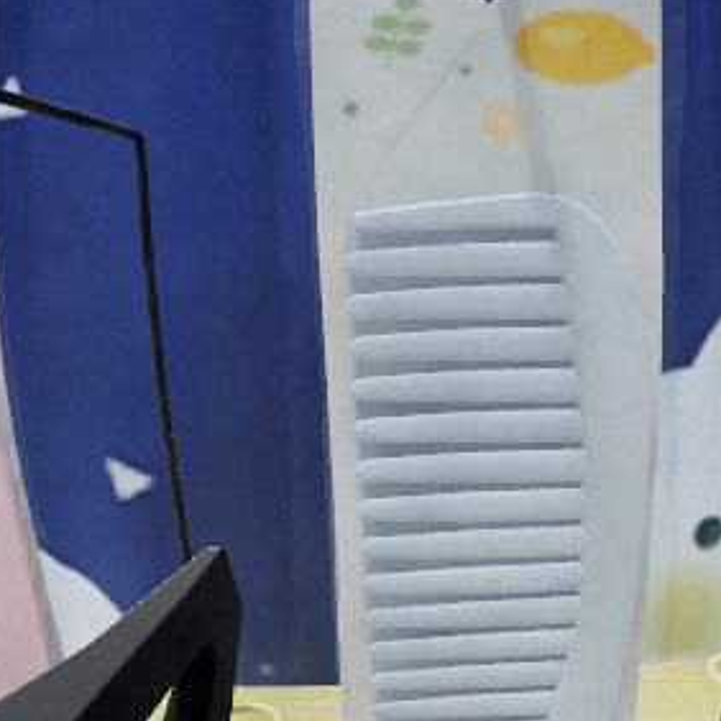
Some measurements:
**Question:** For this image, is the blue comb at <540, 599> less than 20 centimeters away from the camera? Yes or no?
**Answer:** yes

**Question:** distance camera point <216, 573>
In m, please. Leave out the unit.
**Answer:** 0.110

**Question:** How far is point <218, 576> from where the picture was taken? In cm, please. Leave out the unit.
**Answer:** 11.1

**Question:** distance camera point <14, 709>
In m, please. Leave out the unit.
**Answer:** 0.070

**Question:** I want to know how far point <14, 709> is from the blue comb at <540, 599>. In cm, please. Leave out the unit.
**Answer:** 9.4

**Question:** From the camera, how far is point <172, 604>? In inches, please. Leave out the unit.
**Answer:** 3.7

